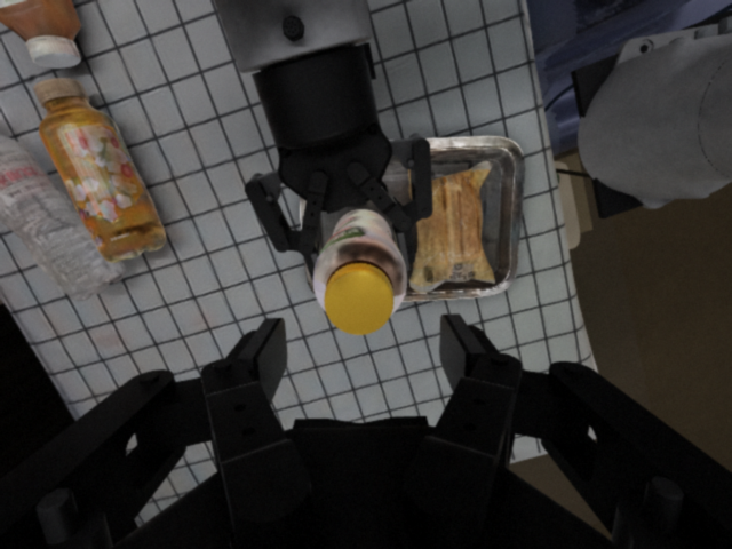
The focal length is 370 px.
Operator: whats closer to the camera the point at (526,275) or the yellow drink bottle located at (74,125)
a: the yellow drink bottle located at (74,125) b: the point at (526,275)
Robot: a
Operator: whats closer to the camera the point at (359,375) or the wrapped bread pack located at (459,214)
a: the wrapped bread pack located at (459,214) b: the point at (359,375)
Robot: a
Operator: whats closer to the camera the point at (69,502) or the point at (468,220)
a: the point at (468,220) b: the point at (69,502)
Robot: b
